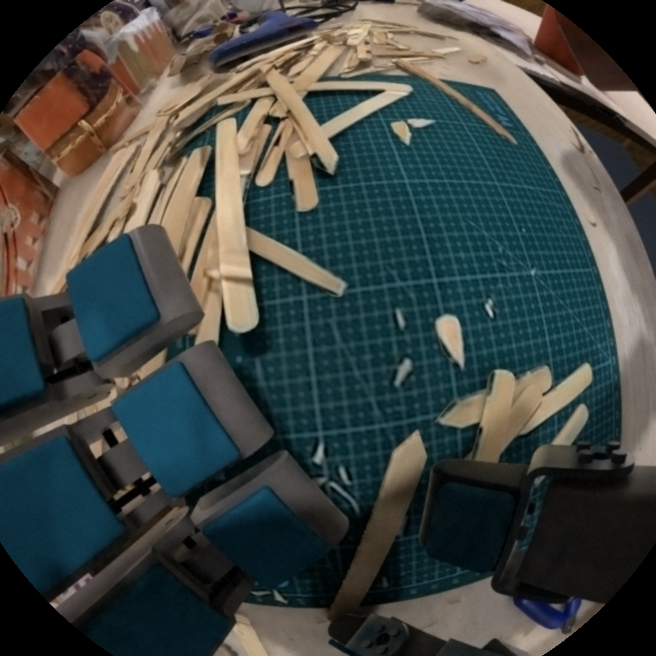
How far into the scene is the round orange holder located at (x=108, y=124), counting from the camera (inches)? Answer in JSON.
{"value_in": 5}
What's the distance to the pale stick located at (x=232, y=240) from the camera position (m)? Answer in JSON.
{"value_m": 0.10}
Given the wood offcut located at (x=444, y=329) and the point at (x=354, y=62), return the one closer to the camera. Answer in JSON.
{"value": "wood offcut located at (x=444, y=329)"}
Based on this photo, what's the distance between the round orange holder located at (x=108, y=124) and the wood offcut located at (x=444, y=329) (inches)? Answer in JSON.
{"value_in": 11}
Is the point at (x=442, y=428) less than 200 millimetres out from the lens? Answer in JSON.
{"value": true}
